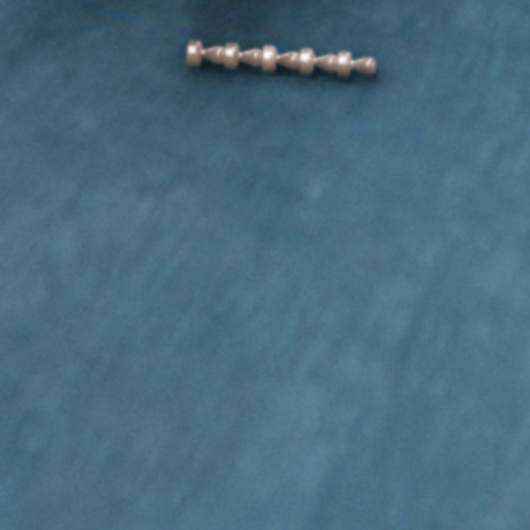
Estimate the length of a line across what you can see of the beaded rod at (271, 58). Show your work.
Physical size ~ 8.0 cm
Edge pixels: (186, 52), (375, 66)
Apparent size = sqrt((375 - 186)**2 + (66 - 52)**2) = 190 px
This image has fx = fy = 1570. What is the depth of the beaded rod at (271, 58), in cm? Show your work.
Distance from the camera = focal length * physical size / apparent size = 1570 * 8.0 / 190 = 66.1 cm
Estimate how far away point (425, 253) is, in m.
0.603
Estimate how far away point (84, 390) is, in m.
0.547
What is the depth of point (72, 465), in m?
0.525
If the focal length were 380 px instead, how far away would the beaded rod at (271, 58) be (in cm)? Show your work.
Distance from the camera = focal length * physical size / apparent size = 380 * 8.0 / 190 = 16.0 cm
